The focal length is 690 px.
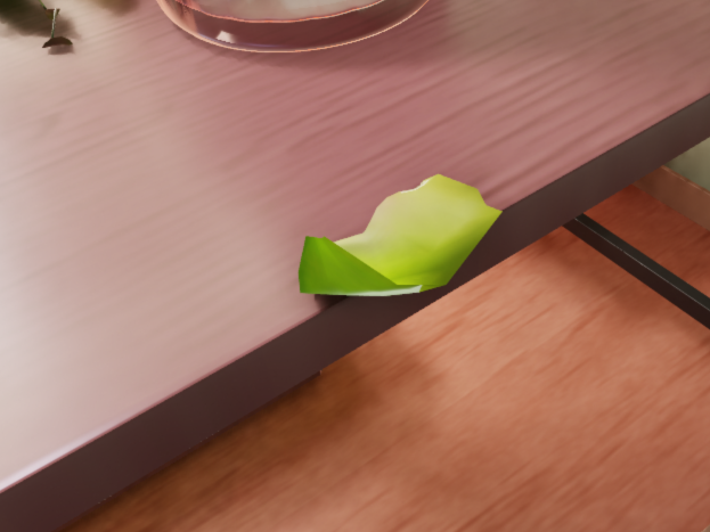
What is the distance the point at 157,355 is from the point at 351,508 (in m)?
0.839

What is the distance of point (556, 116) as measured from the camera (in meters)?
0.178

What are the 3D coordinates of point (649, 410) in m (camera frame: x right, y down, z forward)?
(0.418, 0.206, 0.982)

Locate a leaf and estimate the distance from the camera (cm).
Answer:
(429, 246), 13.8 cm

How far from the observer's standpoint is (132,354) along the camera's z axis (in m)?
0.134

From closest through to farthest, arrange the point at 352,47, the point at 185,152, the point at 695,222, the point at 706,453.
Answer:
the point at 185,152
the point at 352,47
the point at 706,453
the point at 695,222

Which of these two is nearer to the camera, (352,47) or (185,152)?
(185,152)

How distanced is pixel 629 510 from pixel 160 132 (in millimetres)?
879

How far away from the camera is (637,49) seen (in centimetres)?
19.8

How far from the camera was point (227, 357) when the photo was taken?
0.132m

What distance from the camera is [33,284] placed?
0.149m

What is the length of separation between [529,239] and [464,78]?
0.176ft

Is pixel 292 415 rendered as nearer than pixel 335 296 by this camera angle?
No

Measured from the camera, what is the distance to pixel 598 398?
1.003 metres

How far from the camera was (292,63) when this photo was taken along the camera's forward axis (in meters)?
0.207

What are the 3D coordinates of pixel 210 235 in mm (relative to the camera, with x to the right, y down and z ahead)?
(-33, -7, 156)

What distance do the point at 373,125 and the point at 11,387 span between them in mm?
104

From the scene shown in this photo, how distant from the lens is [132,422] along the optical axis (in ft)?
0.407
